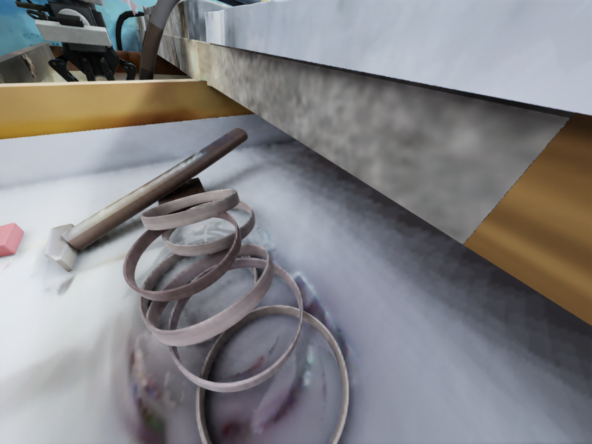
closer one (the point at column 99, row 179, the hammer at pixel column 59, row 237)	hammer at pixel column 59, row 237
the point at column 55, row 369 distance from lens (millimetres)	94
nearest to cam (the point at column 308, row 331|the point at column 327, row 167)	point at column 308, row 331
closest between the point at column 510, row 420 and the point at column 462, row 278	point at column 510, row 420
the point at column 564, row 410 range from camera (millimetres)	93
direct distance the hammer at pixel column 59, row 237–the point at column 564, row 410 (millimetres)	276
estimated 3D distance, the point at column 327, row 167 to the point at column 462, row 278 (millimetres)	167
